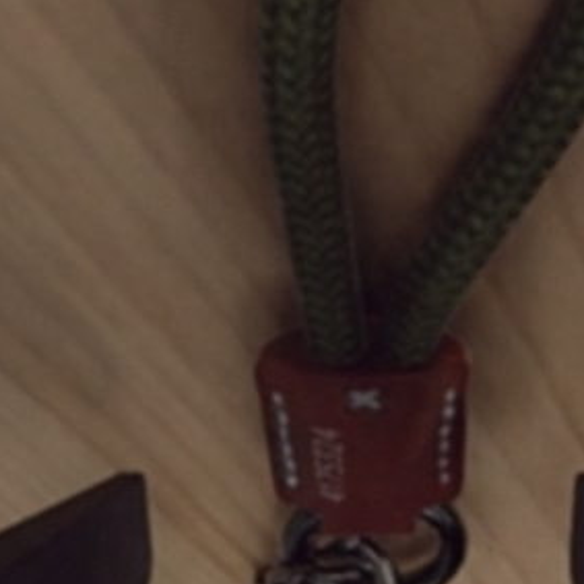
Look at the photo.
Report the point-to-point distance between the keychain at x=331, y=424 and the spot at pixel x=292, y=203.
approx 31 mm
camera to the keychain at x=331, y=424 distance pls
It's about 100 mm away.
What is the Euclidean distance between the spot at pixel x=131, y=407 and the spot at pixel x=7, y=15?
About 57 mm, straight-line.
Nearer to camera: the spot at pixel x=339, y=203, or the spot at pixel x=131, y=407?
Going with the spot at pixel x=339, y=203.
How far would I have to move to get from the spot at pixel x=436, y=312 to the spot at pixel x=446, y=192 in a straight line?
I get 13 mm.
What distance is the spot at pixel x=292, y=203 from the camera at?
The depth is 81 mm.
